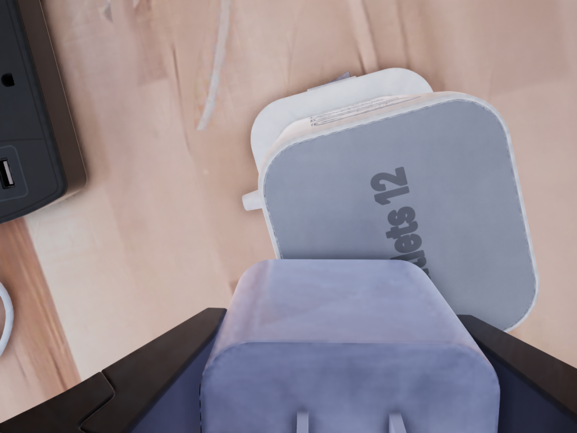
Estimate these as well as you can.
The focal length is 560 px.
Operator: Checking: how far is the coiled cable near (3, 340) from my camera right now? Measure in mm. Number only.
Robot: 298
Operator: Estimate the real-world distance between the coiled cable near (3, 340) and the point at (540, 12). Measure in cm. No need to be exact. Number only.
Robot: 31
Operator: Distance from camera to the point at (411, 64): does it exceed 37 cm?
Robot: no
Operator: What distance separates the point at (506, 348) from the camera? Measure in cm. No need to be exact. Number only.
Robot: 9
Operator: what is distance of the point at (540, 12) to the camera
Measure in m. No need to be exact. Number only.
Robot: 0.26
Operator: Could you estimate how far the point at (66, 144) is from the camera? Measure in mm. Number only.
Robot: 264
